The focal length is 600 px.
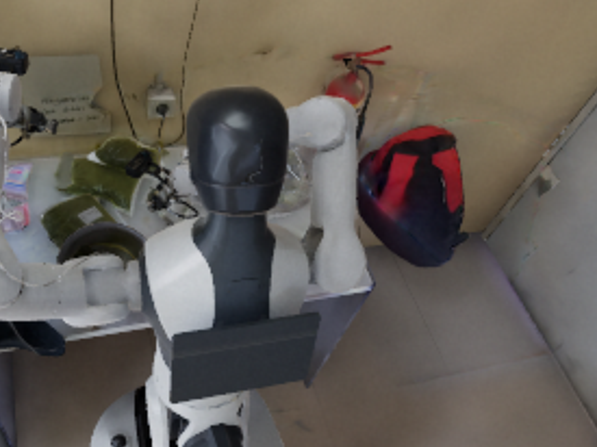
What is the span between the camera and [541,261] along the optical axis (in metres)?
2.793

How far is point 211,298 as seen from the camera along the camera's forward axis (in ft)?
3.407

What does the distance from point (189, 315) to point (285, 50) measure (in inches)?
39.91

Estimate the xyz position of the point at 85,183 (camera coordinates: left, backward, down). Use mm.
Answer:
(613, -1673, -113)

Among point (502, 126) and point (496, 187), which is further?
point (496, 187)

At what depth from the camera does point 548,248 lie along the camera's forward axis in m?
2.748

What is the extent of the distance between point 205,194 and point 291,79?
3.286 ft

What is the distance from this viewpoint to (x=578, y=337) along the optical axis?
265.4 centimetres

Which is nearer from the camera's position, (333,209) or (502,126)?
(333,209)

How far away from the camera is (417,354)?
2.644 metres

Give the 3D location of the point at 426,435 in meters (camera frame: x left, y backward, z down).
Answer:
(-0.490, -2.433, 0.837)

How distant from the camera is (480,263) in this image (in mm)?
3036

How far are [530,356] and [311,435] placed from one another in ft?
3.581

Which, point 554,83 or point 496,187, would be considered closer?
point 554,83

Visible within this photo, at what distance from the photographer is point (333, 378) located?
248.2cm

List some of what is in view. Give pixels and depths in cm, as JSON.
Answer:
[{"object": "large green filled bag", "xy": [90, 172], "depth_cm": 171.5}]

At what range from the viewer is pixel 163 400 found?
1343 millimetres

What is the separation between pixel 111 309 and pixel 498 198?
2286mm
